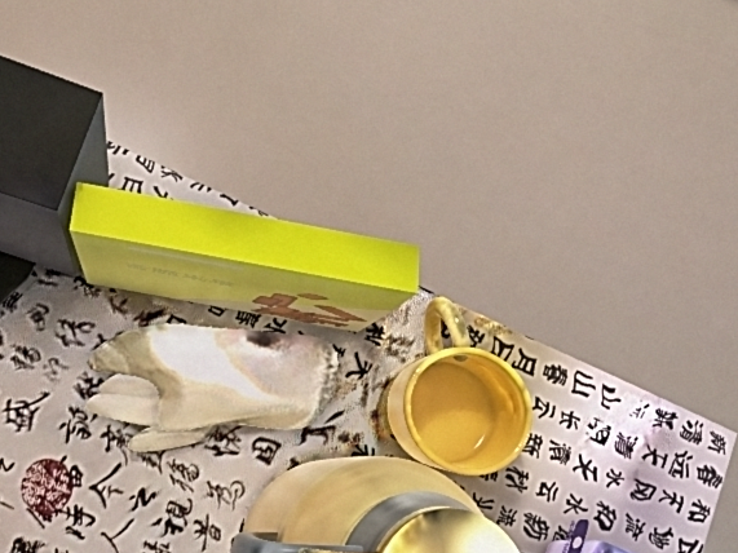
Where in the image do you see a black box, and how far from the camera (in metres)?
(26, 151), 0.625 metres

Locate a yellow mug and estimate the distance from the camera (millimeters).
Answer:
(459, 390), 881 millimeters

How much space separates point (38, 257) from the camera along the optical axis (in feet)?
2.62

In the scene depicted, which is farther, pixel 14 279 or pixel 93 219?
pixel 14 279

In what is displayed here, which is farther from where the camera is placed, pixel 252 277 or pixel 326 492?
pixel 252 277

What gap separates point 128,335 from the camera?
807 millimetres

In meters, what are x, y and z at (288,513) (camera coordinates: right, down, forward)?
(-0.050, 0.144, 0.675)

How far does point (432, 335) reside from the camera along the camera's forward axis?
869 mm

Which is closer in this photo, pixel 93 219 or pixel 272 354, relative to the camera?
pixel 93 219

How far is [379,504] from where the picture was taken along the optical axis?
611 millimetres

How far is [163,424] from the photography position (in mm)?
812

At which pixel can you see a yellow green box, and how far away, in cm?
(194, 234), 66.2 cm

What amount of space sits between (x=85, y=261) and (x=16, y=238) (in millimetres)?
53

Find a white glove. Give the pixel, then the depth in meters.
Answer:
(184, 388), 0.810 meters

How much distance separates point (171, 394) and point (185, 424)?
25mm

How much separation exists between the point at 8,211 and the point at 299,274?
185mm

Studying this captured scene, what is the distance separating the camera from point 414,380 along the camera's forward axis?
2.638ft

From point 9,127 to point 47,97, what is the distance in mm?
28

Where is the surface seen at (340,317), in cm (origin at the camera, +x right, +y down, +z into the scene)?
(-2.2, 3.0, 81.7)

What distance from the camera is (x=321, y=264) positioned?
2.221 feet

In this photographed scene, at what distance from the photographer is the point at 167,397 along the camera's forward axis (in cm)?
81.1
